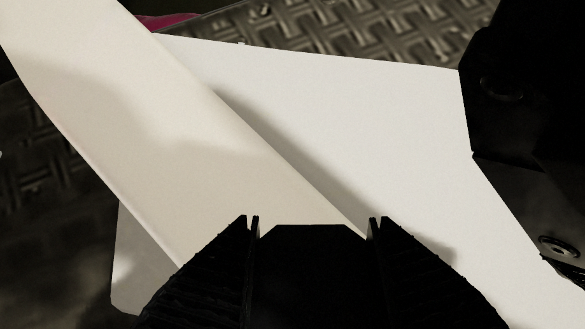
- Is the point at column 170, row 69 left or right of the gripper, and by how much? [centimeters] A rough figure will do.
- Probably 5cm to the left.
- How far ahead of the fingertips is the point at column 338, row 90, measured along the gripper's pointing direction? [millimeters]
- 81mm in the pointing direction.
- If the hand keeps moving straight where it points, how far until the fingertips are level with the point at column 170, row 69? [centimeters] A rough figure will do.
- Roughly 8cm.
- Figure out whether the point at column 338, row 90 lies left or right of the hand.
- Right!
